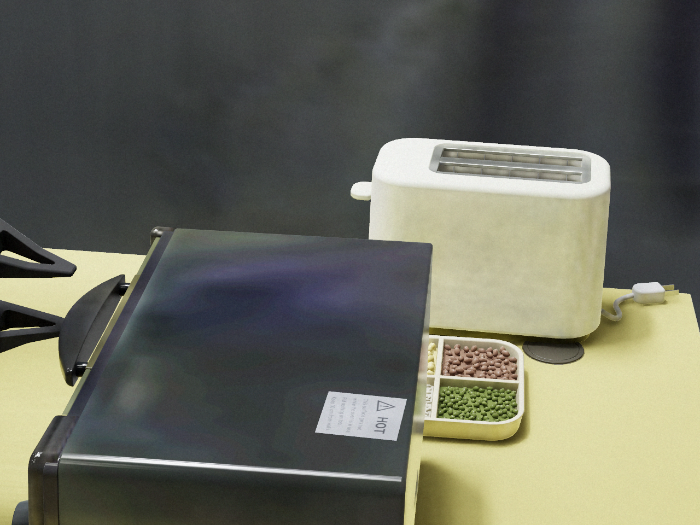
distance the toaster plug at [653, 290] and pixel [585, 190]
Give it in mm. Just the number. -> 201
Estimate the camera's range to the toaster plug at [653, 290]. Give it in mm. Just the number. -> 1535
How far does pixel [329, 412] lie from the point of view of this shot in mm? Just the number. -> 929
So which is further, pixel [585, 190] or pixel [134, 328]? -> pixel [585, 190]
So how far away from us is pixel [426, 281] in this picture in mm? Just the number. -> 1105
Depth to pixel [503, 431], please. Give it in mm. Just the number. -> 1285
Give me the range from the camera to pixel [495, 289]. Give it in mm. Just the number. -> 1430
